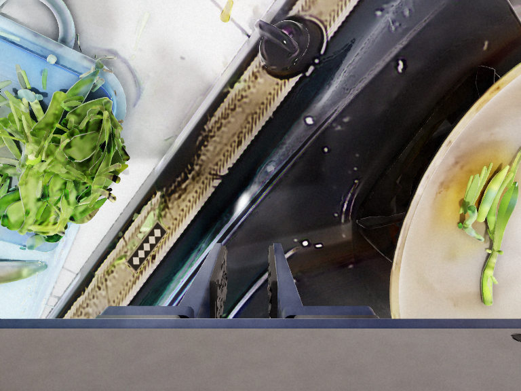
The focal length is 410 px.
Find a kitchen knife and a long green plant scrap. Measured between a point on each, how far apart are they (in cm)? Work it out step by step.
Kitchen knife: at (23, 271), depth ≈ 40.2 cm
Long green plant scrap: at (487, 201), depth ≈ 37.4 cm
Gap in the image plane ≈ 44.2 cm
Depth gap = 40.2 − 37.4 = 2.8 cm
Total distance = √(gap in the image plane² + depth gap²) = √(44.2² + 2.8²) = 44.3 cm
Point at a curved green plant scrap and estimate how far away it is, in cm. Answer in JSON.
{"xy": [470, 208], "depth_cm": 35.6}
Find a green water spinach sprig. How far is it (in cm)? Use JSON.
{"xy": [505, 207], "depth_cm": 37.2}
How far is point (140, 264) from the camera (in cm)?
35.7
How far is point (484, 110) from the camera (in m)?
0.300
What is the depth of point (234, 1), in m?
0.387
